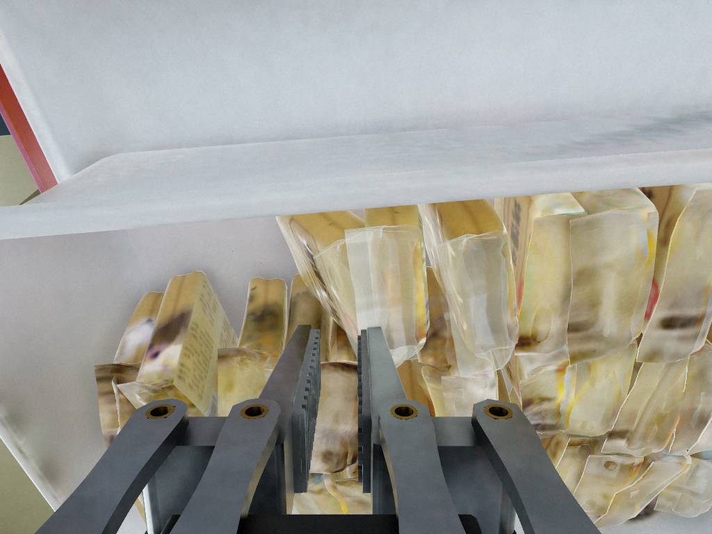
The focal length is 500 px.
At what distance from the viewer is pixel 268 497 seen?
4.20 inches

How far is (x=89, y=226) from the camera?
0.133 metres

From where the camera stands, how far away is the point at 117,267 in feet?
0.760

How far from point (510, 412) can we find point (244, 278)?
0.163 metres

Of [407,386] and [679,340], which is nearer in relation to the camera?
[679,340]

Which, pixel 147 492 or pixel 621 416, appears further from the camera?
pixel 621 416

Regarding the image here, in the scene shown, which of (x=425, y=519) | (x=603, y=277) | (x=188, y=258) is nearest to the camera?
(x=425, y=519)

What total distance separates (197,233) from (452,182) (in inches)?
5.51

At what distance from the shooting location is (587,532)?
2.96 inches

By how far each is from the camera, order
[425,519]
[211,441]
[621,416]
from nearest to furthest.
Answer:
[425,519], [211,441], [621,416]

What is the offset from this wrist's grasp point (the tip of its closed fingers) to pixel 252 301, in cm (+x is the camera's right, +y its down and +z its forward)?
(-4.0, -1.7, 5.2)

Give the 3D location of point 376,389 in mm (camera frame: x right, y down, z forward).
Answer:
(5, 31, 126)

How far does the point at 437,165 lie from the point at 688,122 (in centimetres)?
10.0

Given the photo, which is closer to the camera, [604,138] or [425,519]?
[425,519]

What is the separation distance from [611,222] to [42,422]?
0.693 feet

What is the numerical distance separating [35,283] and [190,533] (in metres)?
0.149

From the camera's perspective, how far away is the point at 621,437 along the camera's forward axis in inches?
8.04

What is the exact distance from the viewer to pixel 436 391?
0.632ft

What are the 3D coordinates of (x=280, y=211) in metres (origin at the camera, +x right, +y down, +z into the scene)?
(-0.020, -0.015, 0.132)

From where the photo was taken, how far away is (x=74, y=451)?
0.208 metres

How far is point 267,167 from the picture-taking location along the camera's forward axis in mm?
169

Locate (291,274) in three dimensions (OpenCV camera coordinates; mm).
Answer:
(-31, 4, 242)

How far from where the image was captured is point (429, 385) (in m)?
0.191

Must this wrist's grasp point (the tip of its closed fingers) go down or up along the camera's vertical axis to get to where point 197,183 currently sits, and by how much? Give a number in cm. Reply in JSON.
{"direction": "up", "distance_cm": 5.8}

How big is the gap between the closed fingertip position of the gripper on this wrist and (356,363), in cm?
1.7

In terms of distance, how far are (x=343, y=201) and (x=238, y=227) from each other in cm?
10.9

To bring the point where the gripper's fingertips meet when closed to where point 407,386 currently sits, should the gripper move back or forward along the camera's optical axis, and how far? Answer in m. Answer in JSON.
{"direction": "forward", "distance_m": 0.085}
